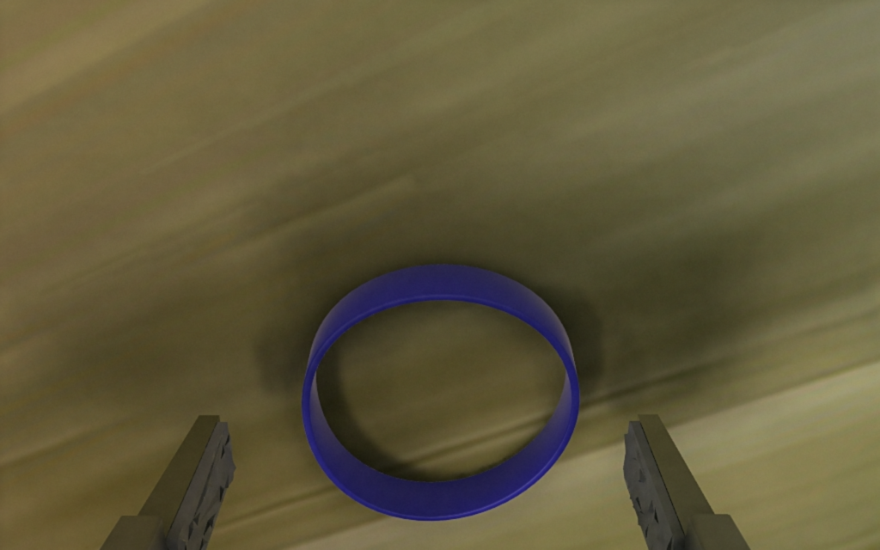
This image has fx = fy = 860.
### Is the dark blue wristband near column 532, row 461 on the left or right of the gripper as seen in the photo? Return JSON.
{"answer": "right"}

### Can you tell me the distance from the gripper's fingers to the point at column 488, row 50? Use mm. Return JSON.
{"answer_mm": 85}

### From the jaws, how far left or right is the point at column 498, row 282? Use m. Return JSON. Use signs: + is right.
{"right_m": 0.015}

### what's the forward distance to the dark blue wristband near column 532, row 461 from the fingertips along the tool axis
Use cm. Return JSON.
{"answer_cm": 1.5}

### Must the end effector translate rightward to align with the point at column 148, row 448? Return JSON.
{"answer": false}

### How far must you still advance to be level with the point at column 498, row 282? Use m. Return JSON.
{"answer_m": 0.010}

